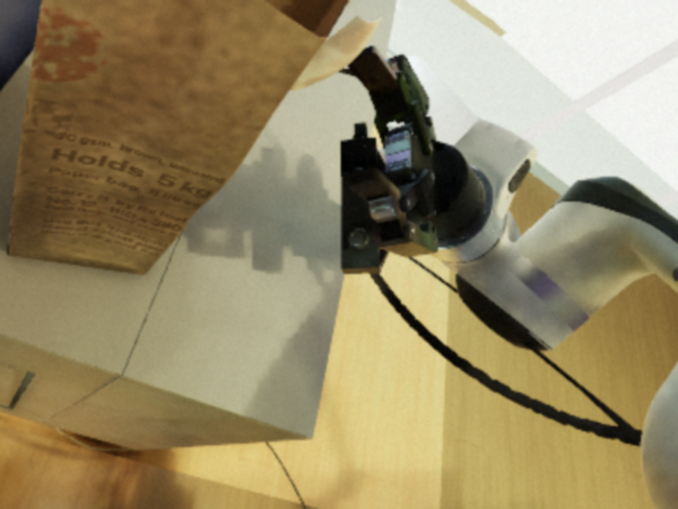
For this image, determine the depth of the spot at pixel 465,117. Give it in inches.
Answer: 57.3
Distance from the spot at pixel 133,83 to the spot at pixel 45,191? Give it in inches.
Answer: 5.5
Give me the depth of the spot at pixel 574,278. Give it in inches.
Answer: 17.2
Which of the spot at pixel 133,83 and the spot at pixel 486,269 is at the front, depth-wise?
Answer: spot at pixel 133,83
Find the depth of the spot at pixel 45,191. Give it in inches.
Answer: 12.8
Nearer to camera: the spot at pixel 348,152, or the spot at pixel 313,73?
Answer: spot at pixel 313,73
